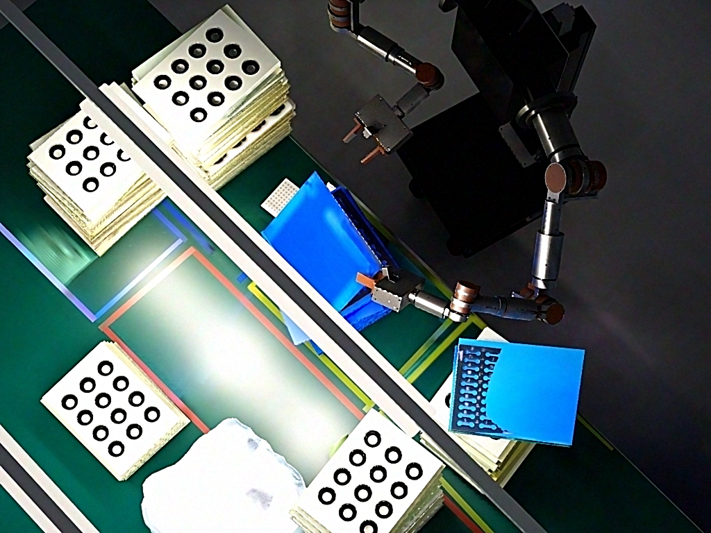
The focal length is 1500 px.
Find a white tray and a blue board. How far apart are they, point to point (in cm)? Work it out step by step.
White tray: at (396, 466), depth ≈ 397.1 cm
Blue board: at (483, 382), depth ≈ 407.2 cm
Offset in the image plane ≈ 32.0 cm
Depth offset = 407.2 - 397.1 = 10.1 cm
Straight-line distance = √(offset in the image plane² + depth offset²) = √(32.0² + 10.1²) = 33.6 cm
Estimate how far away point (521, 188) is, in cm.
504.7
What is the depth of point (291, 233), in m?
4.216
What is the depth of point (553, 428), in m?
4.031
